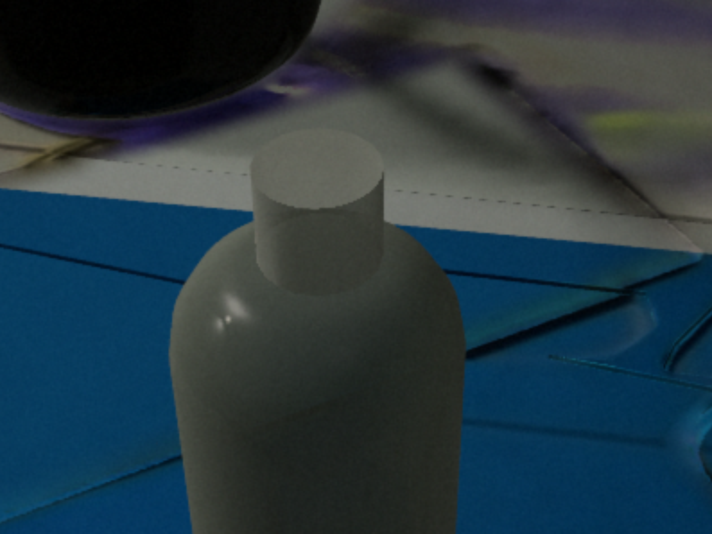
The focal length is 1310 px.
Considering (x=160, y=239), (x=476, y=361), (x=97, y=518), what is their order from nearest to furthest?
1. (x=97, y=518)
2. (x=476, y=361)
3. (x=160, y=239)

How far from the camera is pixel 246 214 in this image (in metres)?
0.221

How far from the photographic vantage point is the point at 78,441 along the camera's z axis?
0.605 feet

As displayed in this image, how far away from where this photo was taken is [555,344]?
198 mm

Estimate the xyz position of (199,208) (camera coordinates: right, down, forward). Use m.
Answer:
(-0.027, -0.010, 0.222)

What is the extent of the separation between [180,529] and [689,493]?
0.068 meters

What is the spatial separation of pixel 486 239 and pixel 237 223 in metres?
0.042

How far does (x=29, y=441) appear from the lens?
18.5cm

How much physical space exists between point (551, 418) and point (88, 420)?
6.6cm

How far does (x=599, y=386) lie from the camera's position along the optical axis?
192 millimetres

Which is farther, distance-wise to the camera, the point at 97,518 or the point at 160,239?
the point at 160,239

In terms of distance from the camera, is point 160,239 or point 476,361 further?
point 160,239

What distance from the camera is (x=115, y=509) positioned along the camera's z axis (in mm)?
176

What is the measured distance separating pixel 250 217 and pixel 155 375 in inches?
1.49

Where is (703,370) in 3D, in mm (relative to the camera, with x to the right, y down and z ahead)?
(51, 15, 194)

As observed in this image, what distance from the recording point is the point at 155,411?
7.43 inches

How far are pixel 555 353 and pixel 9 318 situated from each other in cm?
8.4

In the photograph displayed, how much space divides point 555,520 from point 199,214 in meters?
0.082

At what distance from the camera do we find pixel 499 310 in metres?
0.204

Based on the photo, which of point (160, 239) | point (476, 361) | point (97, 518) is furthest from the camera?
point (160, 239)

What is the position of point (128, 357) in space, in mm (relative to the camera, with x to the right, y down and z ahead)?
(-34, 14, 197)

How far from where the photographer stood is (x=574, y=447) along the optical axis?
0.602 ft

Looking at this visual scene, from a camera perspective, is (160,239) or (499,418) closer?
(499,418)
